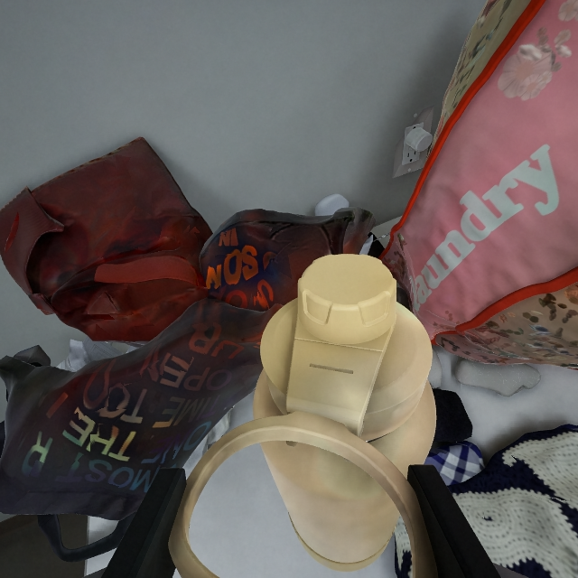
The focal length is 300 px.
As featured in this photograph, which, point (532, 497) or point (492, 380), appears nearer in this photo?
point (532, 497)

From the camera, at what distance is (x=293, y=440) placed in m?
0.091

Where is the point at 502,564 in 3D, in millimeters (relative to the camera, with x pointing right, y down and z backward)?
(192, 248, -265)

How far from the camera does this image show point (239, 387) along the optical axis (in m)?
0.329

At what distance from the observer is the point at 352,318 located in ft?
0.348

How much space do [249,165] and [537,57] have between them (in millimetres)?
335

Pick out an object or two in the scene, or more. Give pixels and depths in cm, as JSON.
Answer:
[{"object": "dark red bag", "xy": [79, 247], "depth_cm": 36.9}, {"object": "yellow water bottle", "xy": [350, 506], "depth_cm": 12.3}, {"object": "small grey cloth", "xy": [498, 379], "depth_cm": 39.6}]

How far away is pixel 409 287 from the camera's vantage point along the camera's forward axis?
0.443m

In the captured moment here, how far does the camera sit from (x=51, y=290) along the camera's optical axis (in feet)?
1.206

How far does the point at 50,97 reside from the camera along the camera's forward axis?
31.7 cm

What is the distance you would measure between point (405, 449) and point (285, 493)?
0.068 metres

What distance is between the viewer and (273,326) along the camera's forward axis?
135mm

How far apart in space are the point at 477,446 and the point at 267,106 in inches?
20.60

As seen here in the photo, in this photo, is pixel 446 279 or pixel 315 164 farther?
pixel 315 164

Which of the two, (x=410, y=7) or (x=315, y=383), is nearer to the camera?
(x=315, y=383)

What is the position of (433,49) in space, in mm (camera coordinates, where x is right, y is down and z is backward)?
(204, -337, -415)

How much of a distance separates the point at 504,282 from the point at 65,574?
1.774 meters

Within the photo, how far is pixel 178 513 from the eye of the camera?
0.254ft
